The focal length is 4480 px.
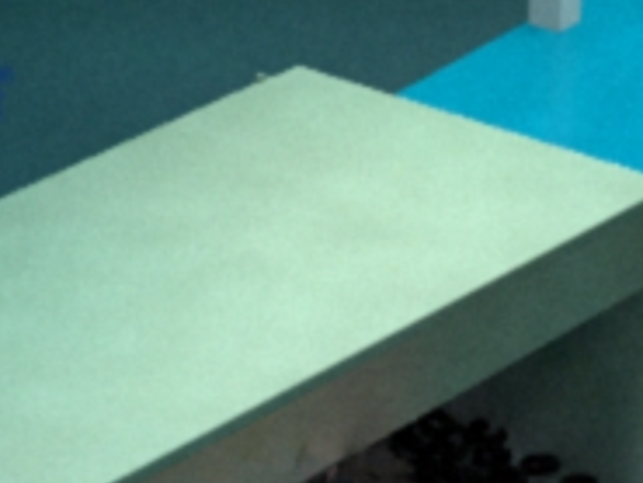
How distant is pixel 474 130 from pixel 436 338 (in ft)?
1.094

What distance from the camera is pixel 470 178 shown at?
11.587 ft

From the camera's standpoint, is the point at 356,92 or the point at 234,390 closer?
the point at 234,390

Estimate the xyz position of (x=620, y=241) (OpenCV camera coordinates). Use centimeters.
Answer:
(23.4, 0.0, 349.8)

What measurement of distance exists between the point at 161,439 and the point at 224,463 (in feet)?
0.211

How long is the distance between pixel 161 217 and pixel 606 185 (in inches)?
13.93

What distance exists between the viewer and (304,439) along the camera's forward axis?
323.3cm

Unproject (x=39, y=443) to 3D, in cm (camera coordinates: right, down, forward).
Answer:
(-19.6, 14.0, 311.3)

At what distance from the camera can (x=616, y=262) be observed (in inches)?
137.89

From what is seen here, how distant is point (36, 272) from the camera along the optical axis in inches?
132.59

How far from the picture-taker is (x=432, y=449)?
369.4 centimetres

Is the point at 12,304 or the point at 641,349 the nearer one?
the point at 12,304

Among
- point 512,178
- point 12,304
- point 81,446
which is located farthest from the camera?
point 512,178

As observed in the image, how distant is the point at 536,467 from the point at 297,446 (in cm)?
47.9

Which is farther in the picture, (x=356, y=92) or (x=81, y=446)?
(x=356, y=92)

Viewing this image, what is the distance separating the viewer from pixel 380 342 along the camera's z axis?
3270 millimetres

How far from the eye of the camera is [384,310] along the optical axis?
331.0cm

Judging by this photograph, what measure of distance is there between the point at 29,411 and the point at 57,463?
0.083 m

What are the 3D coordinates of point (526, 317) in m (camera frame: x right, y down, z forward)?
(0.157, 0.058, 3.422)

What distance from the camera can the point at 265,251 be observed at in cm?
340.4

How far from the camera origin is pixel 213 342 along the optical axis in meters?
3.261

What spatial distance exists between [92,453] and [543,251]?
1.549ft

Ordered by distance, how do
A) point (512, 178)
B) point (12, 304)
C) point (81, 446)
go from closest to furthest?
1. point (81, 446)
2. point (12, 304)
3. point (512, 178)
